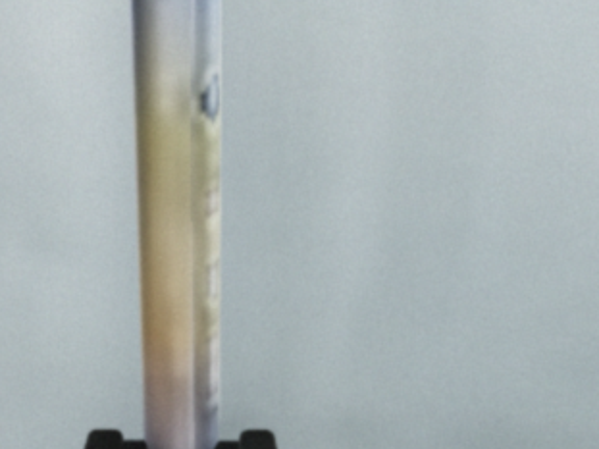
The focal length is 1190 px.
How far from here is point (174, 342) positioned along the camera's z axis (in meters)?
0.134

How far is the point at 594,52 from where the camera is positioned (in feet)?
0.553

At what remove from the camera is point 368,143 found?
17.1 centimetres

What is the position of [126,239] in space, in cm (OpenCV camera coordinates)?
(-2.5, 0.2, 17.4)

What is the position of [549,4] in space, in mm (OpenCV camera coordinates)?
(34, -30, 166)

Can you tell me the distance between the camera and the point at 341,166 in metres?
0.172

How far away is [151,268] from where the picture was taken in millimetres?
132

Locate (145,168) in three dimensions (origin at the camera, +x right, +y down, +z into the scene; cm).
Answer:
(-1.7, -0.6, 12.8)

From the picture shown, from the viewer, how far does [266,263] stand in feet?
0.581

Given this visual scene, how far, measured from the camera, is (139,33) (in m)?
0.123

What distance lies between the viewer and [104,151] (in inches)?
6.66

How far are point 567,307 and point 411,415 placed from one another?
29mm

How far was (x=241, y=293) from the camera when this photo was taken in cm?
17.8
